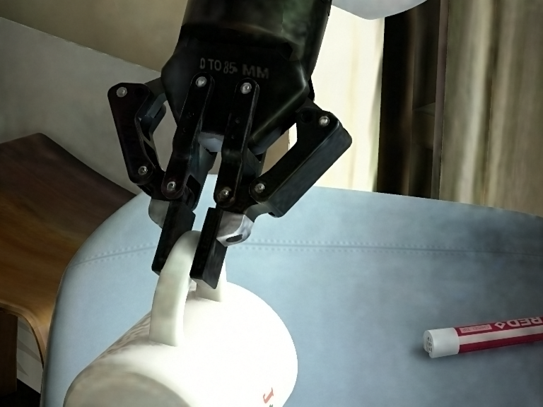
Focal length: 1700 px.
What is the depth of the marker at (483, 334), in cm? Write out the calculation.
Actual size ≈ 1.7 cm
Opposite edges: (482, 323), (485, 349)
Size in pixels = √((485 - 482)² + (349 - 323)²) = 26 px
Distance = focal length · actual size / size in pixels = 1700 · 1.7 / 26 = 111.2 cm
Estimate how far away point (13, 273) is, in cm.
172.8
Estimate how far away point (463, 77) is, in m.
1.857
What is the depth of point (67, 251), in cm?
178.6
